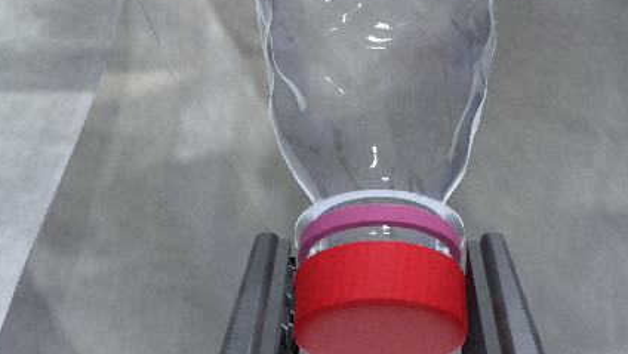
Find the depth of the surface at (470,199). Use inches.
That's 8.3 inches.
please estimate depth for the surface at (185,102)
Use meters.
0.226 meters.
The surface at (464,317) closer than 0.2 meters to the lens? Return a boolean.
true
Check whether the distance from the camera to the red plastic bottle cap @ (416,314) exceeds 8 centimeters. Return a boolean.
true
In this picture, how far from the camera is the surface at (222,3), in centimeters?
Close to 24.3 centimeters.
